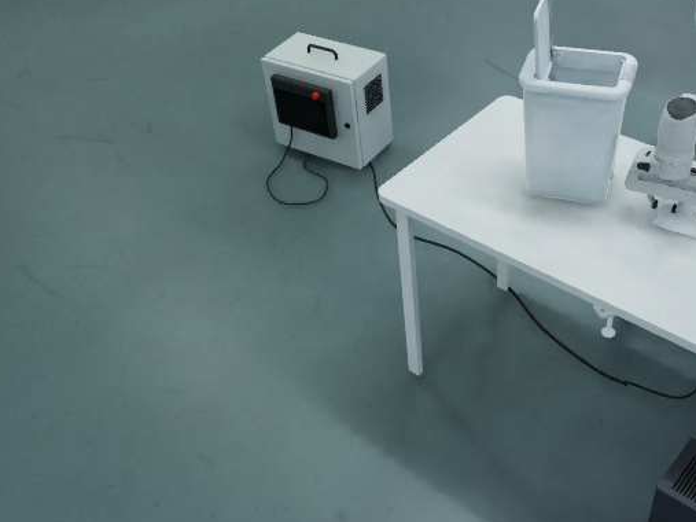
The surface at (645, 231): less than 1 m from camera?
no
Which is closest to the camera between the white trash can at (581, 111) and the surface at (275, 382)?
the white trash can at (581, 111)
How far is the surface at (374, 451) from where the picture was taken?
2.53 m
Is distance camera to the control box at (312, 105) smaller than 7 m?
yes
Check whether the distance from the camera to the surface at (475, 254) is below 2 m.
no
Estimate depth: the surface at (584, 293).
1.89 m
